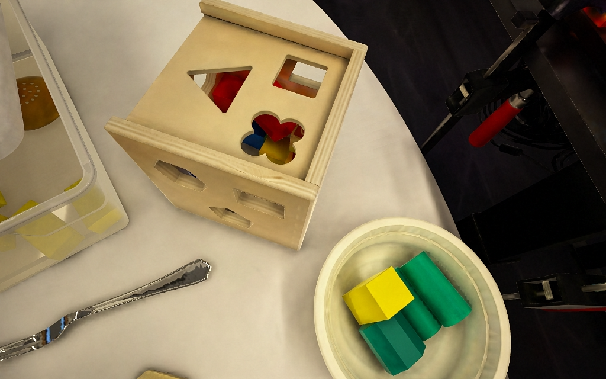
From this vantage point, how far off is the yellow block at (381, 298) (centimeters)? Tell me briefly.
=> From the lens, the yellow block at (381, 298) is about 22.5 cm away.
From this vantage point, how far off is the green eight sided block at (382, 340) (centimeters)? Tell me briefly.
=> From the lens, the green eight sided block at (382, 340) is about 23.9 cm away.
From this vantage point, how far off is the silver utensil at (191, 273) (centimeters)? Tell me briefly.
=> From the lens, the silver utensil at (191, 273) is about 28.4 cm away.
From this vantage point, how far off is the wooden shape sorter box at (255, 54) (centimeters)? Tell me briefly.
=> From the lens, the wooden shape sorter box at (255, 54) is about 23.3 cm away.
